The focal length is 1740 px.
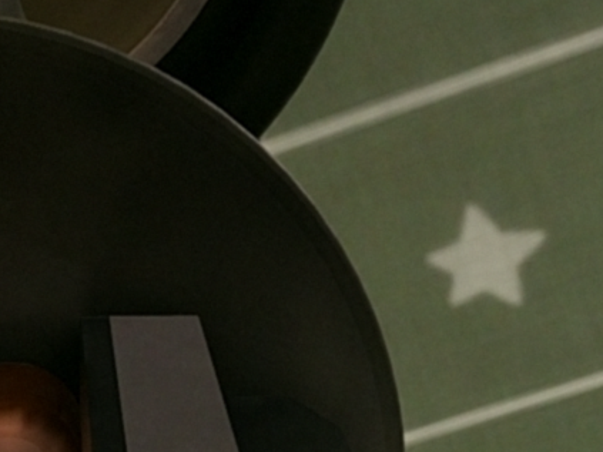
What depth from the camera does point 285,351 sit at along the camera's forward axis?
10.4 centimetres

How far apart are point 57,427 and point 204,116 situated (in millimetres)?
20

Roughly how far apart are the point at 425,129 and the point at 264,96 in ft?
0.240

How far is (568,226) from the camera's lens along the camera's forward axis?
224mm

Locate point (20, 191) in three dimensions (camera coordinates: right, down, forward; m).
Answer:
(-0.016, -0.002, 0.099)

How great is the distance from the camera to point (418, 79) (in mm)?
212

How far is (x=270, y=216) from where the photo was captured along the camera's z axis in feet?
0.335

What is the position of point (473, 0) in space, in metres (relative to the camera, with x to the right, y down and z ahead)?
(0.020, -0.026, 0.208)

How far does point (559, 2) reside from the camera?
210 mm

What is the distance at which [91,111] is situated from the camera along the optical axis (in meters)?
0.099

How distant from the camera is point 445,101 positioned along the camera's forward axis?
0.701 feet

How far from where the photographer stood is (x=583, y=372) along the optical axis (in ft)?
0.768

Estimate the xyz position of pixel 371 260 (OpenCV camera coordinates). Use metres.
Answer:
(0.009, 0.004, 0.222)

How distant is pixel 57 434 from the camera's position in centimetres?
9.5
